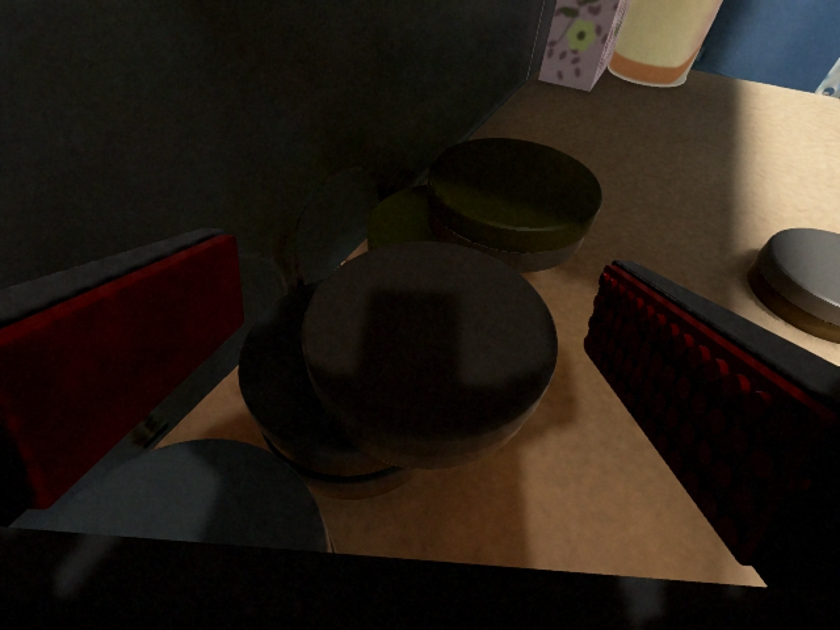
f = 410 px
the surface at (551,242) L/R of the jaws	Right
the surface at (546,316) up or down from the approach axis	Down
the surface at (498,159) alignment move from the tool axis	Right: 3 centimetres and up: 3 centimetres
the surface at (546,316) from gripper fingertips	5 centimetres
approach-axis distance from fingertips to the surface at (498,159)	11 centimetres
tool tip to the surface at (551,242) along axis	7 centimetres
